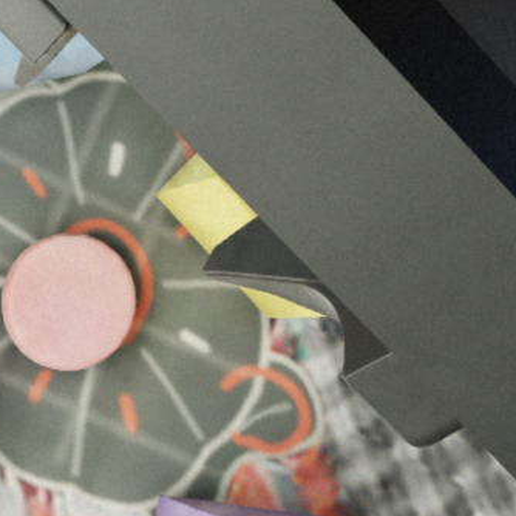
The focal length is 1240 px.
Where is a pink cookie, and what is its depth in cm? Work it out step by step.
Position in the image: (68, 292)
Edges: (20, 350), (117, 253)
Apparent size = √((117 - 20)² + (350 - 253)²) = 137 px
True size ≈ 4.5 cm
Depth = focal length · true size / apparent size = 1240 · 4.5 / 137 = 40.7 cm
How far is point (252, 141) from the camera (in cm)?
14.0
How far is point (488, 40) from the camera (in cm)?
16.0
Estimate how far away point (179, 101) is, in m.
0.140
